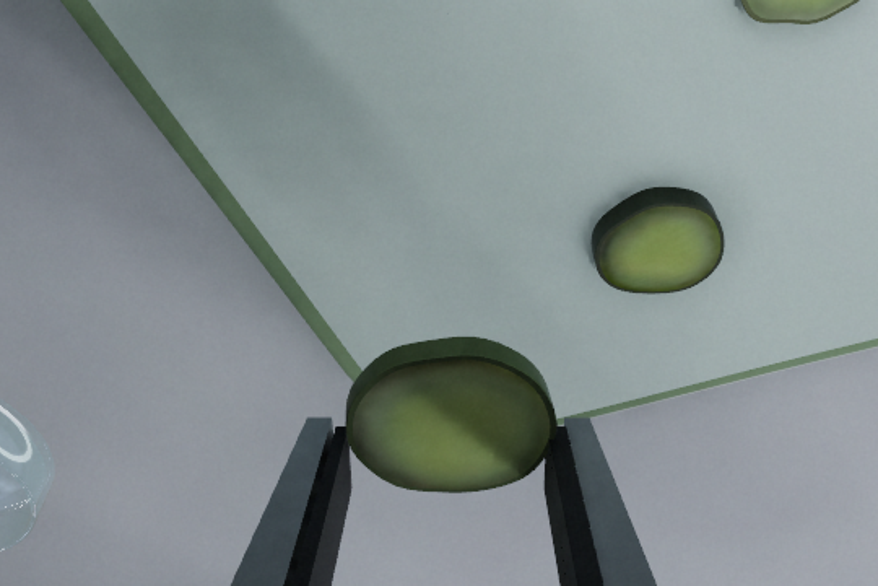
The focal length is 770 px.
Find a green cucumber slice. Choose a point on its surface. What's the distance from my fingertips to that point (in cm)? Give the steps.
Where the fingertips would meet: pixel (448, 455), depth: about 12.7 cm
Green cucumber slice: pixel (438, 433), depth: about 12.1 cm
Ahead = object depth - fingertip depth = 12.1 - 12.7 = -0.6 cm
Right of the fingertips: about -0.1 cm
Down from the fingertips: about -0.5 cm
Distance = sqrt(ahead^2 + right^2 + down^2) = sqrt((-0.6)^2 + (-0.1)^2 + (-0.5)^2) = 0.8 cm
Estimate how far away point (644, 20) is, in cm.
16.0
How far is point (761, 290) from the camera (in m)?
0.213
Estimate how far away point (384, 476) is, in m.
0.127
